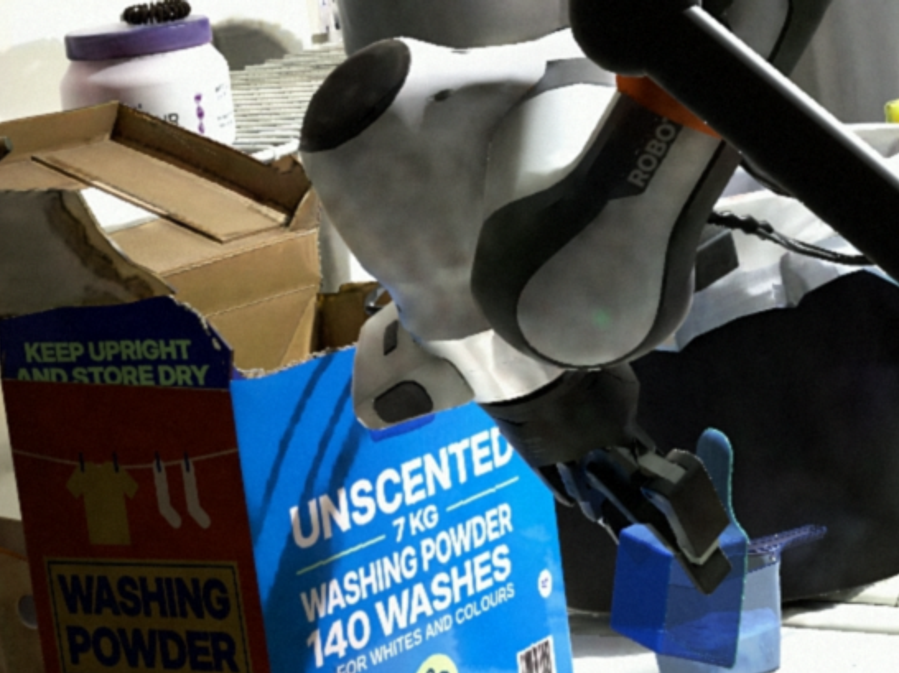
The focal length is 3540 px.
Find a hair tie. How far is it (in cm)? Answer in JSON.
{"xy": [130, 13], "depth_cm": 221.3}
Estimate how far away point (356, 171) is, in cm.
164.0
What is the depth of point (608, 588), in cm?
220.1
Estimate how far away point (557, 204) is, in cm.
155.8
